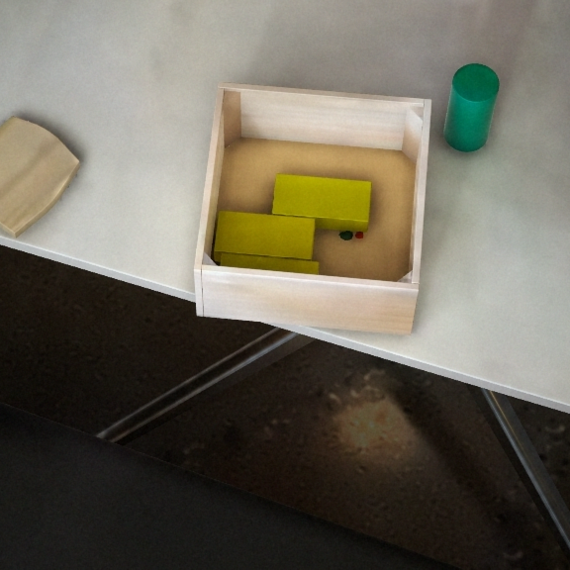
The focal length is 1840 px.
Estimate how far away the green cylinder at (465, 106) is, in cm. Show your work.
Real size: about 2.9 cm
Edge pixels: (448, 103), (493, 112)
Size in the image = sqrt((493 - 448)^2 + (112 - 103)^2) = 46 px
Depth = focal length * real size / size in the image = 1840 * 2.9 / 46 = 116.0 cm
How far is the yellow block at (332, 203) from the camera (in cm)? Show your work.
Real size: about 6.0 cm
Edge pixels: (273, 198), (369, 207)
Size in the image = sqrt((369 - 273)^2 + (207 - 198)^2) = 96 px
Depth = focal length * real size / size in the image = 1840 * 6.0 / 96 = 115.0 cm
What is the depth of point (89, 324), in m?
1.952
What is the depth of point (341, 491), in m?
1.861
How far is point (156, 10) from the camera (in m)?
1.245
